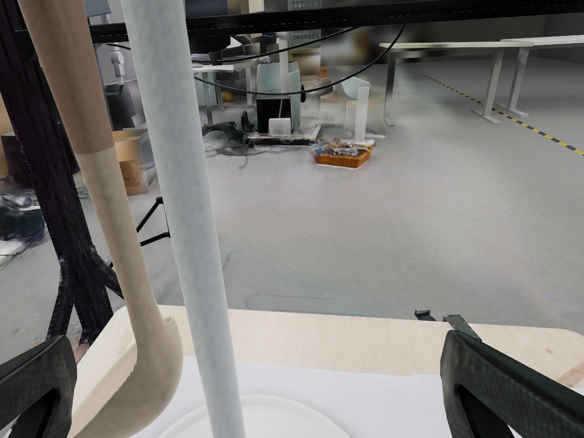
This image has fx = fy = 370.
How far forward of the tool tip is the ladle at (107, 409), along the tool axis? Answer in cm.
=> 5.3
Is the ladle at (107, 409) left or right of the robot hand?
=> left
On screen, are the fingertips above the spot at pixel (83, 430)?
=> yes
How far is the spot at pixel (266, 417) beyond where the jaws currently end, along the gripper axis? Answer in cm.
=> 16.4
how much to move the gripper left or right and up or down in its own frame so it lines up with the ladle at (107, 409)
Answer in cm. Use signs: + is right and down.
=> (-7.1, 8.6)
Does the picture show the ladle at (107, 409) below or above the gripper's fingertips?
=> below
